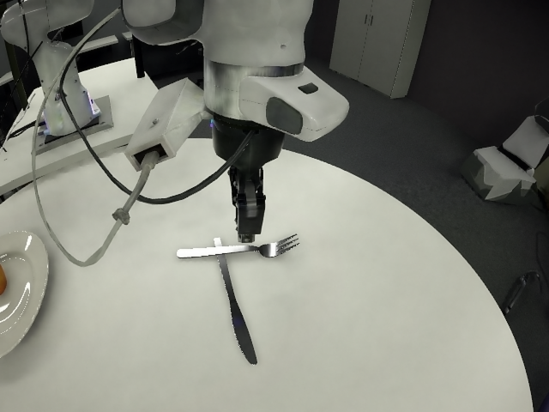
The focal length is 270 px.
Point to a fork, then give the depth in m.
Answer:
(271, 253), 0.403 m

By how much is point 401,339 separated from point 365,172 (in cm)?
166.6

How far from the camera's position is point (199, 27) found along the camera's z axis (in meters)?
0.166

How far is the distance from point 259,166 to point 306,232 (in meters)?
0.217

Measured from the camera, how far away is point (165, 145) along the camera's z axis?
0.178 m

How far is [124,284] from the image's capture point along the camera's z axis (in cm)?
34.0

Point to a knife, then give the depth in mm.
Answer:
[248,346], 299 mm

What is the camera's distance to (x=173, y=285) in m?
0.351

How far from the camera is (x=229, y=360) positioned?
0.285 meters

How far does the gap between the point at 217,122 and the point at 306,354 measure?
284mm

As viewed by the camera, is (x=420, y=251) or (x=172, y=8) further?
(x=420, y=251)

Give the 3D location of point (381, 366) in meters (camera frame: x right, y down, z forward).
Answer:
(0.138, 0.208, 0.284)

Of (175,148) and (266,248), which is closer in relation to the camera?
(175,148)

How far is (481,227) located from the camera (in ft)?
5.031

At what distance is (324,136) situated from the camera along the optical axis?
7.141ft

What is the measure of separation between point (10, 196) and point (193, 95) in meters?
0.616

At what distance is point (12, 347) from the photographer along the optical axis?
20.1 centimetres

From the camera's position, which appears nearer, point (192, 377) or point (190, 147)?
point (192, 377)

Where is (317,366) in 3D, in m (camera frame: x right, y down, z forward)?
(0.053, 0.197, 0.287)
